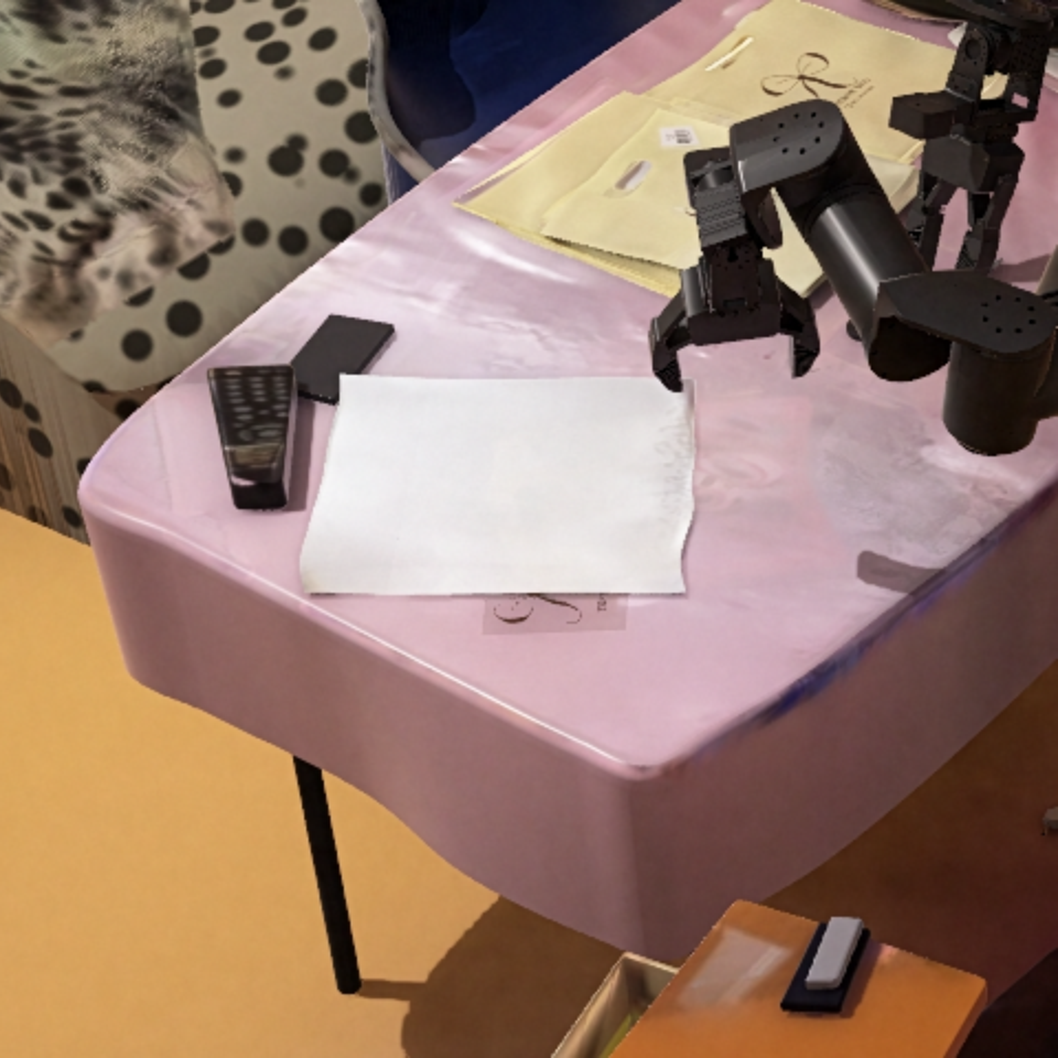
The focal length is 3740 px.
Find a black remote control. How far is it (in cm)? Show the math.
Position in the image: (254, 433)
Edge pixels: (218, 436), (293, 436)
Span in pixels = 293 - 218 = 75 px
Actual span ≈ 7.2 cm
Distance from the camera = focal length · actual span / span in pixels = 3740 · 7.2 / 75 = 359.0 cm
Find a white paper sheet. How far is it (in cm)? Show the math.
Position in the image: (428, 474)
Edge pixels: (322, 484), (692, 487)
Span in pixels = √((692 - 322)² + (487 - 484)²) = 370 px
Actual span ≈ 35.2 cm
Distance from the camera = focal length · actual span / span in pixels = 3740 · 35.2 / 370 = 355.8 cm
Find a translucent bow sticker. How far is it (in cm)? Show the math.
Position in the image: (552, 609)
Edge pixels: (484, 613), (625, 613)
Span in pixels = 625 - 484 = 141 px
Actual span ≈ 12.8 cm
Distance from the camera = focal length · actual span / span in pixels = 3740 · 12.8 / 141 = 339.5 cm
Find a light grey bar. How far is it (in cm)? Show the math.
Position in the image: (821, 964)
Edge pixels: (802, 956), (852, 980)
Span in pixels = √((852 - 802)² + (980 - 956)²) = 55 px
Actual span ≈ 4.8 cm
Distance from the camera = focal length · actual span / span in pixels = 3740 · 4.8 / 55 = 326.4 cm
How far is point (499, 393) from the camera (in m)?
3.64
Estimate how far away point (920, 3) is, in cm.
405.0
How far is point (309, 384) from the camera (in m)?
3.68
